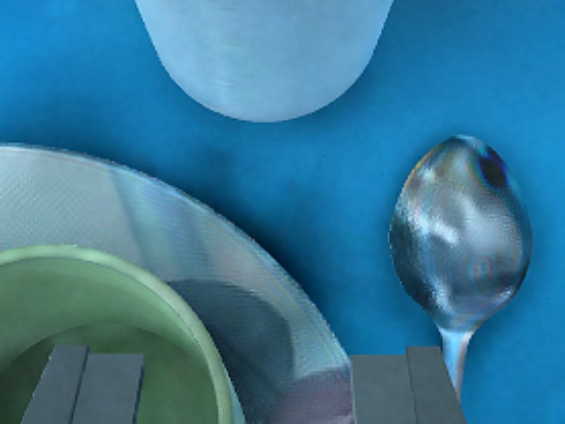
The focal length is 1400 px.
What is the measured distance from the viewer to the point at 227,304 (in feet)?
1.296

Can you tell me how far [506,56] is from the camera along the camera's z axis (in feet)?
1.403

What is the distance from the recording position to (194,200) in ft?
1.304

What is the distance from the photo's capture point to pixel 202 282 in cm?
39.7

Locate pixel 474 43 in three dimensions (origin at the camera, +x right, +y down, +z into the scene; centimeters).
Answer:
(5.9, -5.2, 42.9)

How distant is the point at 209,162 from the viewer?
418 millimetres

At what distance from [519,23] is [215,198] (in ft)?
0.356

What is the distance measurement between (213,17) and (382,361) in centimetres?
16.1

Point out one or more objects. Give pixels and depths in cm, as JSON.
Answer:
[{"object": "metal spoon", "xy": [476, 221], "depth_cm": 41.2}]

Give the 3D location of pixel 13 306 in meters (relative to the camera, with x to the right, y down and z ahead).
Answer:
(-0.066, 0.023, 0.345)

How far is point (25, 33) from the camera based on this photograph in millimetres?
429

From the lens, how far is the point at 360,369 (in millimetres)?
187

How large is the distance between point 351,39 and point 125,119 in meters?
0.088

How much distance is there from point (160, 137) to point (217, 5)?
10.4 cm

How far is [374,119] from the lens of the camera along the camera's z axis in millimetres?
422
